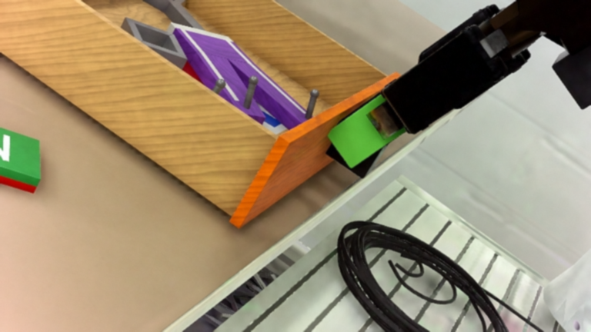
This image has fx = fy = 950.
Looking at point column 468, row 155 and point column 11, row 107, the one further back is point column 468, row 155.
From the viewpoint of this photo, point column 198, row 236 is 0.425 m away.
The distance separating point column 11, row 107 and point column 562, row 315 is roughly 0.630 m.
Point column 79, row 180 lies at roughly 0.413 m from the camera.
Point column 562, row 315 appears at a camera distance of 0.906 m.
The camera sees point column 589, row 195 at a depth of 2.166 m.
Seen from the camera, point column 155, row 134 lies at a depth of 0.453 m.
